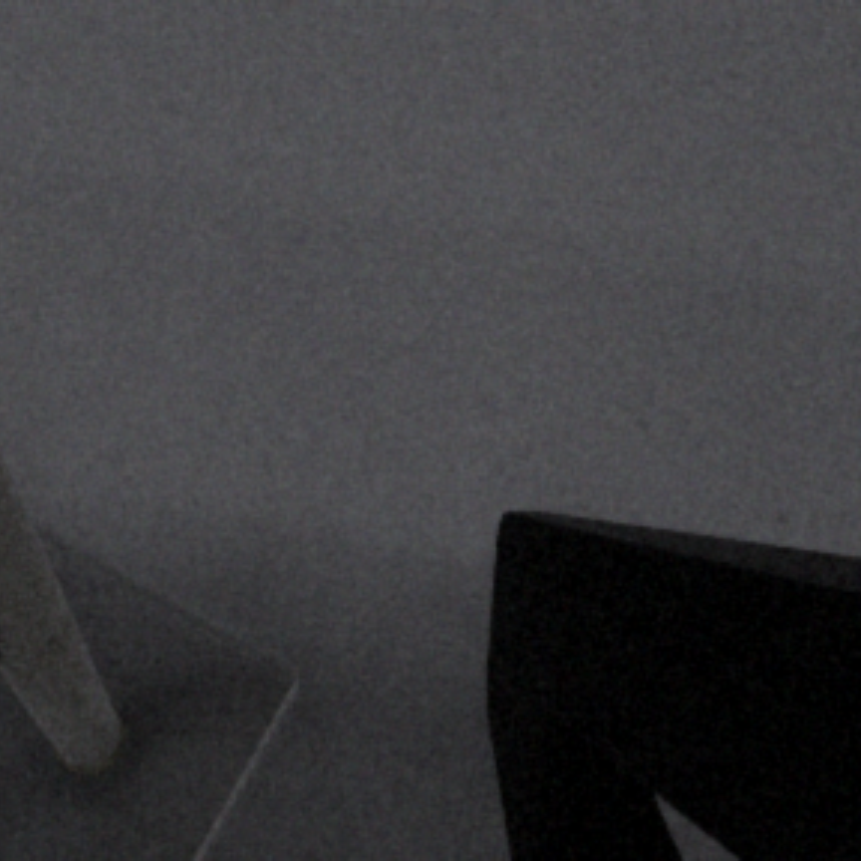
- Pixel (443, 820) on the left side of the tool? True or false?
= false
- Lateral shift needed to align the end effector with pixel (781, 378) in centimetres? A rough figure will do. Leave out the unit. Positive means right.
= +6
- If the gripper moves 3.5 cm in the direction it points, is it still short of pixel (443, 820), or not? True or false?
= false
- vertical offset, wrist-cam image, gripper line to pixel (443, 820)
Use centimetres. A rough figure will do. Leave out the unit. Positive means up.
= -4
